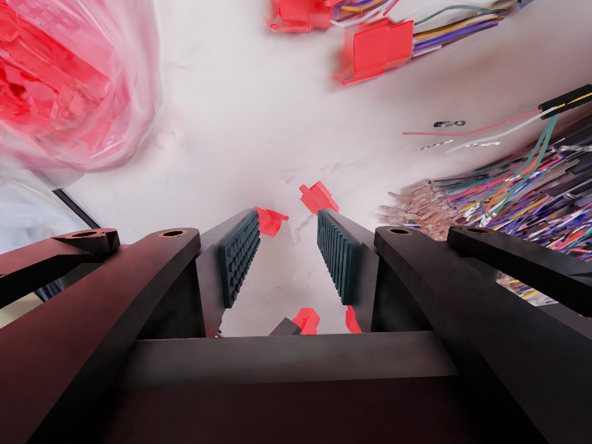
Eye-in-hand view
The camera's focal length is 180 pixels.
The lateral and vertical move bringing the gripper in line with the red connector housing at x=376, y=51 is 5 cm right and 10 cm up.
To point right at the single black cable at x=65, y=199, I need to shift 29 cm left and 0 cm up.
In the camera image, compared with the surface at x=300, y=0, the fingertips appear lower.
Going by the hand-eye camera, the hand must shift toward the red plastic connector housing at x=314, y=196 up.
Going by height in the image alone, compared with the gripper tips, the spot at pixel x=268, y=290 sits lower.
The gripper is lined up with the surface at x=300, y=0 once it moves 1 cm right and 12 cm up.
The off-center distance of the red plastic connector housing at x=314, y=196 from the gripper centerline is 2 cm right.
